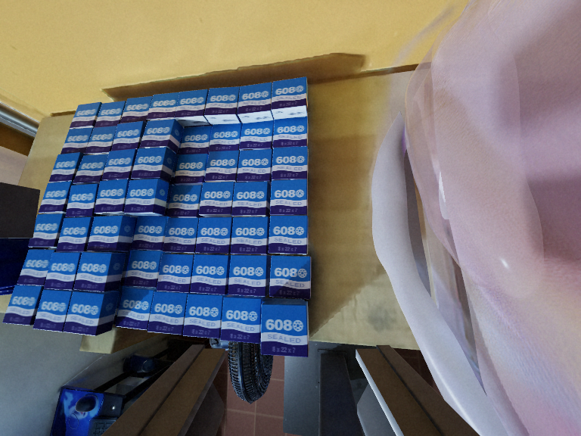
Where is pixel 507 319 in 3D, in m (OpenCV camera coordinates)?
(0.101, 0.047, 0.088)

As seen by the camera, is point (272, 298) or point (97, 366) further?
point (97, 366)

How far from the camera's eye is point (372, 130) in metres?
0.198

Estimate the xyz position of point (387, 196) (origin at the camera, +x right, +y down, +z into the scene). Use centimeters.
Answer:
(8.0, -1.8, 15.5)

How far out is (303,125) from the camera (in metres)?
0.196

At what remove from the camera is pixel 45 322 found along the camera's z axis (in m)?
0.176

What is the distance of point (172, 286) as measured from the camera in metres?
0.180

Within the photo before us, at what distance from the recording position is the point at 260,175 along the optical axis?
191 millimetres

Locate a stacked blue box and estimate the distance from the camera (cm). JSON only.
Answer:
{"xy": [97, 315], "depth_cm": 16.9}

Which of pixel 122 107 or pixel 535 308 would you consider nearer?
pixel 535 308

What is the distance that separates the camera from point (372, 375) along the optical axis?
0.053m

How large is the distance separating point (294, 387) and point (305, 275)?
52.40 inches

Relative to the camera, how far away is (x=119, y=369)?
1205 millimetres

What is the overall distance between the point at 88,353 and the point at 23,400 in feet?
0.769

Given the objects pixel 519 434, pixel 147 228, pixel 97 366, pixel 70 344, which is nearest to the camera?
pixel 519 434

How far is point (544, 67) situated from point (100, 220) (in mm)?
319

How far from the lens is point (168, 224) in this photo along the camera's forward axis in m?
0.195

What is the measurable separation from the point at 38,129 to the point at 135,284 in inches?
12.46
